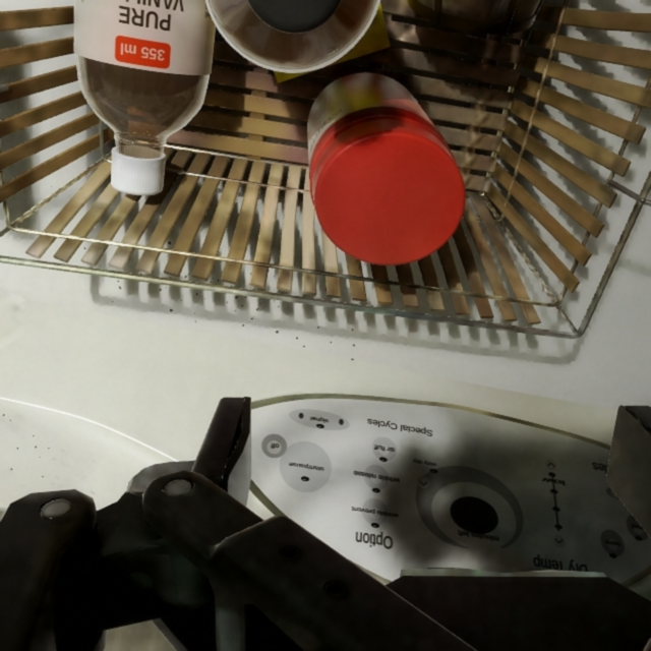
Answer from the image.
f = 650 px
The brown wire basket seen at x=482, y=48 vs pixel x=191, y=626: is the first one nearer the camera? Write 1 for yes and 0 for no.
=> 0
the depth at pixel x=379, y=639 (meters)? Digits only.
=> 0.072
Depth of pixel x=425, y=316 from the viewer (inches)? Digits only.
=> 13.6
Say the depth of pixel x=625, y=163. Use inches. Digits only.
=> 12.5
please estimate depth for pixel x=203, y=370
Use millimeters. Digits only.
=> 444
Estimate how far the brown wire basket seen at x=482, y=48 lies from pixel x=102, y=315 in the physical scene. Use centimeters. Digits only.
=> 29.8
